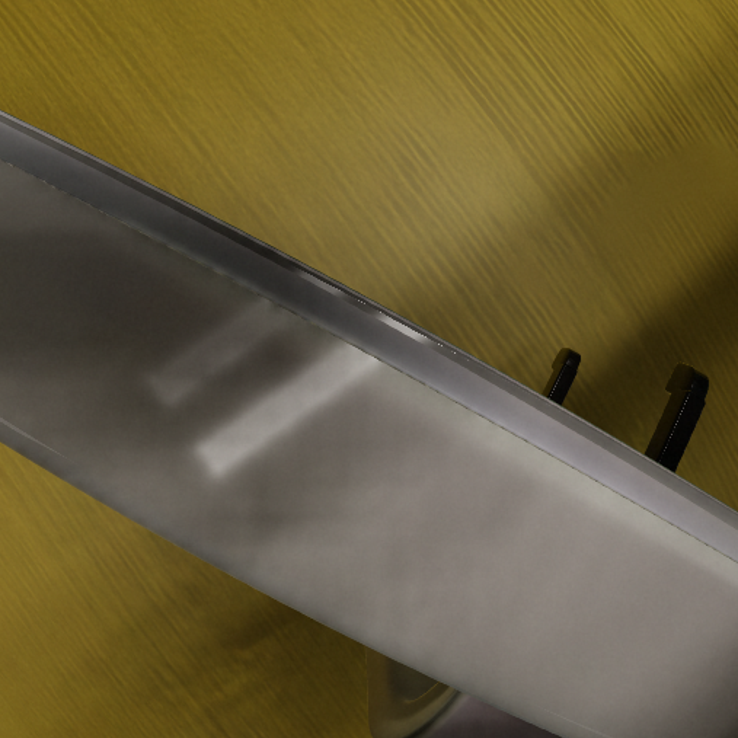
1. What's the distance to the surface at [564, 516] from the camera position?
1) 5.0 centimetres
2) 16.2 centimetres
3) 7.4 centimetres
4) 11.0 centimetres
3
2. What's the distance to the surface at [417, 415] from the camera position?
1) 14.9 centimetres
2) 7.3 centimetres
2
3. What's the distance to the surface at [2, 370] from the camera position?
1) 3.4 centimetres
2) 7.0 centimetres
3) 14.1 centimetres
2
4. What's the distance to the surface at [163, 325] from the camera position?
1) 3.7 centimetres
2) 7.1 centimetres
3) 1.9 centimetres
2
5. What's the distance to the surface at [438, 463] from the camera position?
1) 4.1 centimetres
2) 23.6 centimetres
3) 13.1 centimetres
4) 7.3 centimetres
4
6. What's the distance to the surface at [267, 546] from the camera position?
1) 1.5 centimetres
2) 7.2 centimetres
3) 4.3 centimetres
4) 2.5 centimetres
2
